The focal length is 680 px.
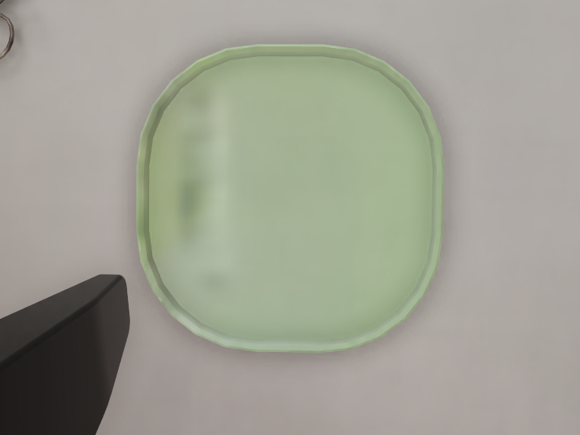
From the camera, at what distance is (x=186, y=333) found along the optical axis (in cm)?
15.4

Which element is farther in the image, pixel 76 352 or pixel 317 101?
pixel 317 101

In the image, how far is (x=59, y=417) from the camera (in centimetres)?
8.8

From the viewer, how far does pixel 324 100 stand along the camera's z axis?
0.15m

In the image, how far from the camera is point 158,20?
0.496 feet

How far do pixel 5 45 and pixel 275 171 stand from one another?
6.8 centimetres

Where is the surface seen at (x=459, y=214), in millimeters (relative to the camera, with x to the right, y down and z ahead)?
(38, -1, 150)

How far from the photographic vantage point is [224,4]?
0.15 metres

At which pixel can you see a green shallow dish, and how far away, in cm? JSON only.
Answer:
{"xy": [302, 219], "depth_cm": 14.9}

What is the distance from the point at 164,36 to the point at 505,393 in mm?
111

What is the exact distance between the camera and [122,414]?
155 mm

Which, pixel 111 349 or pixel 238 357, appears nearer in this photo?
pixel 111 349

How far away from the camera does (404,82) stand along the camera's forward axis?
0.468 ft

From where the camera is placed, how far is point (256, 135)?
0.488ft

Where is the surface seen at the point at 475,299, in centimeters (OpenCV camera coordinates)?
(4.1, 1.8, 15.1)

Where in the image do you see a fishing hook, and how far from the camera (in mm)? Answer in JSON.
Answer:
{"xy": [1, 57], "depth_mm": 151}

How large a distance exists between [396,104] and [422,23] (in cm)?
1.9

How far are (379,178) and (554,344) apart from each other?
0.177 ft
